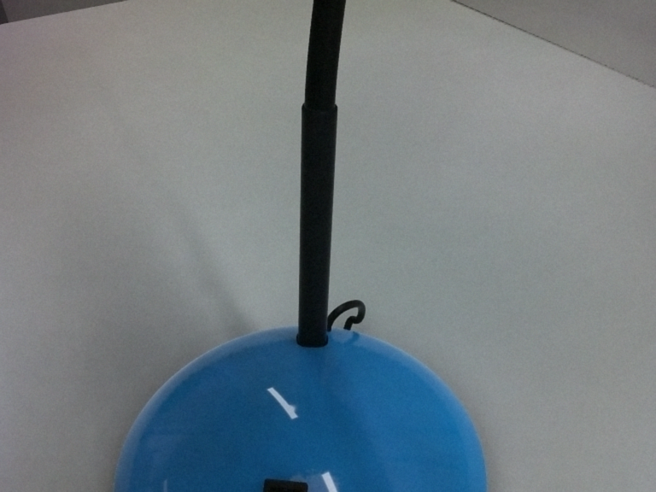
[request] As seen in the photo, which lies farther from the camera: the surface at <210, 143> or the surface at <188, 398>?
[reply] the surface at <210, 143>
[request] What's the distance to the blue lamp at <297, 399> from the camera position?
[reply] roughly 239 millimeters
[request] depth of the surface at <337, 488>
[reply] roughly 217 millimeters
